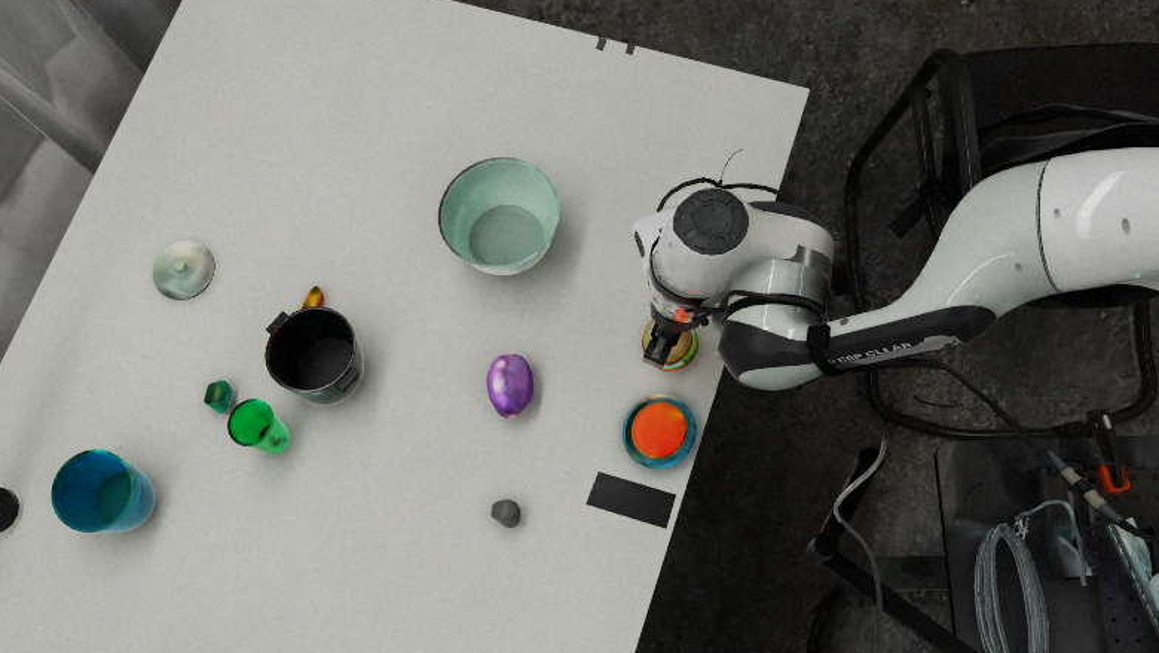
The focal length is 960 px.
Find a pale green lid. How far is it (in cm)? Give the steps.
Pixel: (187, 278)
Opposite edges: (160, 292), (206, 247)
Apparent size = sqrt((206 - 160)^2 + (292 - 247)^2) = 64 px
Actual size: about 9.1 cm
Distance from the camera = focal length * actual size / apparent size = 960 * 9.1 / 64 = 136.5 cm
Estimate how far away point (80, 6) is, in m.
1.642
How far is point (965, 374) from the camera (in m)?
2.050
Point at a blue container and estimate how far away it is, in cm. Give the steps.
Pixel: (116, 493)
Opposite edges: (102, 449), (102, 532)
Apparent size = 532 - 449 = 83 px
Actual size: about 10.7 cm
Distance from the camera = focal length * actual size / apparent size = 960 * 10.7 / 83 = 123.8 cm
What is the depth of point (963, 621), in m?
1.221
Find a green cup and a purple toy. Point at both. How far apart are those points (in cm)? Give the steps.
Green cup: at (251, 432), depth: about 128.6 cm
Purple toy: at (511, 384), depth: about 123.1 cm
Gap across the image: about 35.6 cm
Depth gap = 128.6 - 123.1 = 5.5 cm
Straight-line distance = sqrt(gap across the image^2 + depth gap^2) = sqrt(35.6^2 + 5.5^2) = 36.0 cm
